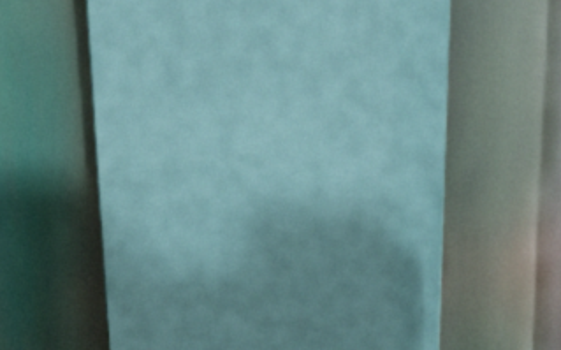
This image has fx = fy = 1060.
### How much more distant from the viewpoint is point column 74, row 254 than point column 248, row 78?
0.029 m

### Can you estimate how far point column 556, row 18 is from point column 74, row 254?
a) 0.183 m
b) 0.086 m
b

### Depth estimate for point column 556, row 18, please.
a) 0.323 m
b) 0.161 m
b

### What's the depth to point column 282, row 53?
a) 0.073 m
b) 0.103 m
c) 0.051 m
d) 0.147 m
d

### Point column 308, row 108 to point column 248, row 78, how far?
0.009 m

### Give the depth of point column 479, row 111 relative to the camera.
a) 0.166 m
b) 0.034 m
c) 0.076 m
a

### What's the z-distance of point column 50, row 60 from the camera?
a) 0.166 m
b) 0.103 m
c) 0.039 m
d) 0.064 m
a

